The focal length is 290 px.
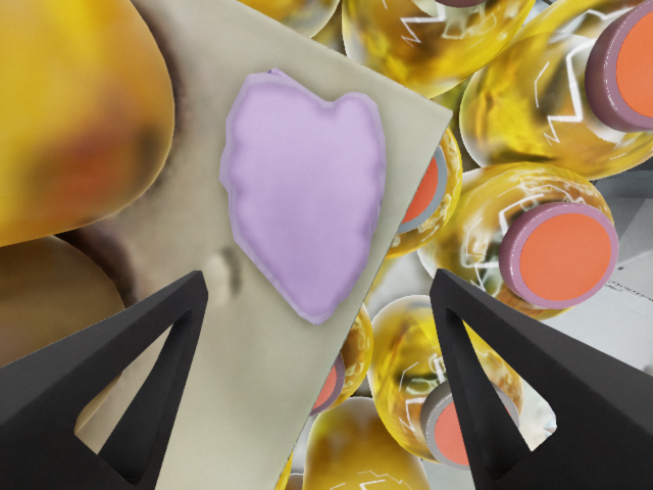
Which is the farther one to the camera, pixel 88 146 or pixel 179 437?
pixel 179 437

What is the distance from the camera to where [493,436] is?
8.5 cm

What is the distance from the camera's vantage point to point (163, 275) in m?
0.172

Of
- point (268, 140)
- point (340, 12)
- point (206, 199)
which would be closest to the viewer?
point (268, 140)

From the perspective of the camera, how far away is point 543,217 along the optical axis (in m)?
0.188

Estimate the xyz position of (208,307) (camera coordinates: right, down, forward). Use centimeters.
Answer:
(-7.1, 3.8, 17.7)

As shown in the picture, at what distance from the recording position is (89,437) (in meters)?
0.193

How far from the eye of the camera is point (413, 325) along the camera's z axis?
10.16 inches

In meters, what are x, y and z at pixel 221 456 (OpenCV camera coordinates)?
(-0.070, 0.142, 0.198)

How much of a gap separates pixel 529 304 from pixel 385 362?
119 mm

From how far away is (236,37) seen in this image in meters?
0.149

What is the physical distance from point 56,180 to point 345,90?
12.9 centimetres

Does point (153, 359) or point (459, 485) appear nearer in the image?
point (153, 359)

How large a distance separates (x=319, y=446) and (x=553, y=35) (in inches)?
15.31

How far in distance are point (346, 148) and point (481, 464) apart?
13.0cm

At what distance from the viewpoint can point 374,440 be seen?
28.6 centimetres

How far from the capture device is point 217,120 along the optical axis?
0.513 ft
